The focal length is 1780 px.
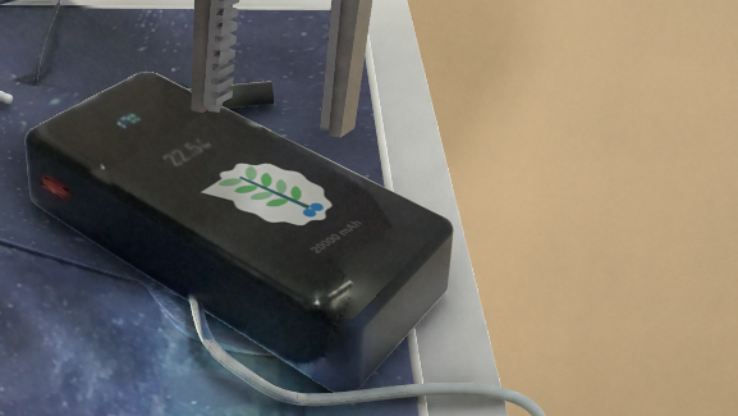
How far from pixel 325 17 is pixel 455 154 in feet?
2.137

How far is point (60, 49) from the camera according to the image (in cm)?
78.9

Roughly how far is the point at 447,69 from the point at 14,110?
0.708m

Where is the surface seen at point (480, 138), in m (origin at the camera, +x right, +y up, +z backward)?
(0.091, 0.057, -1.461)

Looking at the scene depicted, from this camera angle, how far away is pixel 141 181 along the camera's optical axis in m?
0.651

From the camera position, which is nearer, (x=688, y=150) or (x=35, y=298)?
(x=35, y=298)

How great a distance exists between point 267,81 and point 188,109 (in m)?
0.071

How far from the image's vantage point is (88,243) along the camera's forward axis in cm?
67.3

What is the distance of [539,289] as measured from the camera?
1.560 m

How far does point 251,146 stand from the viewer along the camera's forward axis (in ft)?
2.208

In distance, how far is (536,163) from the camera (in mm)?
1481

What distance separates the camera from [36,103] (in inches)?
29.61

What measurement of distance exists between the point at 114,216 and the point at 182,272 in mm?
36

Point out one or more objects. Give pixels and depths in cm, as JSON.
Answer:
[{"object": "black power bank", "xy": [326, 251], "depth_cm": 62.3}]

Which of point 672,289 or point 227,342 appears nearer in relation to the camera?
point 227,342

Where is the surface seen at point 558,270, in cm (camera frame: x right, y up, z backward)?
(16.5, -5.5, -155.0)

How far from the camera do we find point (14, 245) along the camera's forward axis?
2.199ft

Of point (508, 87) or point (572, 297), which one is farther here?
point (572, 297)
